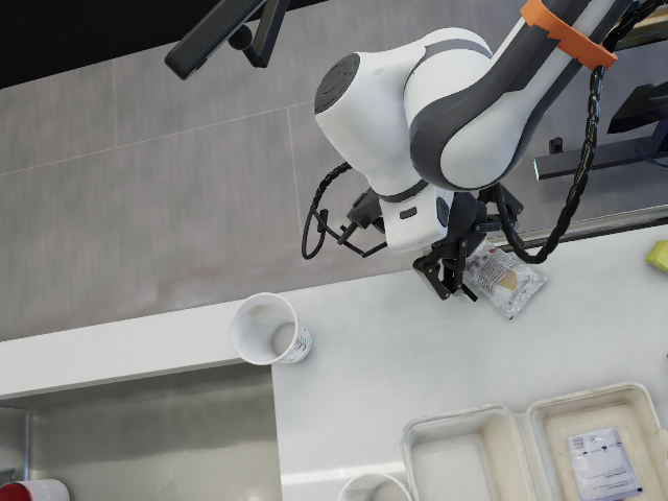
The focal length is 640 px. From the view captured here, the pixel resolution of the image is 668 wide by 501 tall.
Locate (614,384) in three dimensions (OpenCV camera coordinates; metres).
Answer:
(0.331, 0.158, 0.759)

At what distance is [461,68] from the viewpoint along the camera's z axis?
1.856ft

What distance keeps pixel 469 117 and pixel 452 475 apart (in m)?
0.451

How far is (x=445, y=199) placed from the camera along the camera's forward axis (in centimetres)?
67.7

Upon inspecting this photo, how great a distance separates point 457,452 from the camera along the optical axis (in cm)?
78.1

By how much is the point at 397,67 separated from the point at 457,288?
11.78 inches

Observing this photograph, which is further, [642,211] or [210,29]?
[642,211]

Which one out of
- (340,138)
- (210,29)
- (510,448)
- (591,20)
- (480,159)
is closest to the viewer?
(591,20)

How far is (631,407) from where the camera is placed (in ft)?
2.534

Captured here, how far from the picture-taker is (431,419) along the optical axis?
74.0 cm

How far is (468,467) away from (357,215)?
332mm

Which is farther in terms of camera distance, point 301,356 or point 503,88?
point 301,356

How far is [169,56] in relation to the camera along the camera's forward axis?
671 millimetres

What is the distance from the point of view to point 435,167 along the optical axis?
1.807 feet

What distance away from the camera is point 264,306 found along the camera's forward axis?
2.769 feet

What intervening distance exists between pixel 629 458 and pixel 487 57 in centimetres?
49.8

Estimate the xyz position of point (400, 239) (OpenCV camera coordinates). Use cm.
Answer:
(6.9, -1.1, 67.3)
